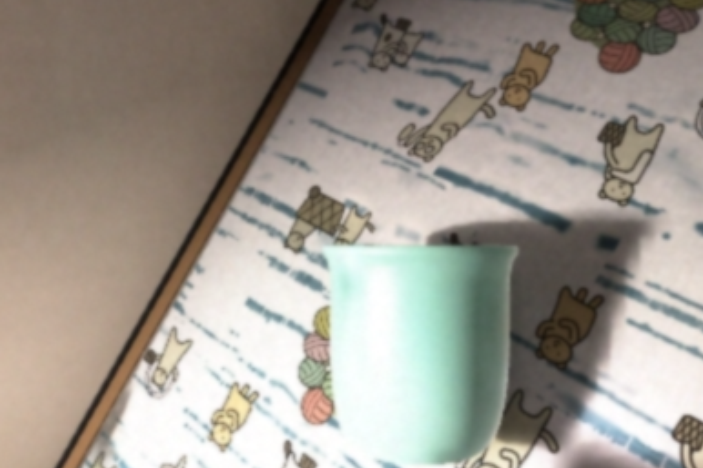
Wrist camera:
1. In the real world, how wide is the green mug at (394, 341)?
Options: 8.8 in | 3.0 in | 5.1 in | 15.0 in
3.0 in
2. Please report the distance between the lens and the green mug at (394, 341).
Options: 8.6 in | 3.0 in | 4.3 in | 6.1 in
8.6 in
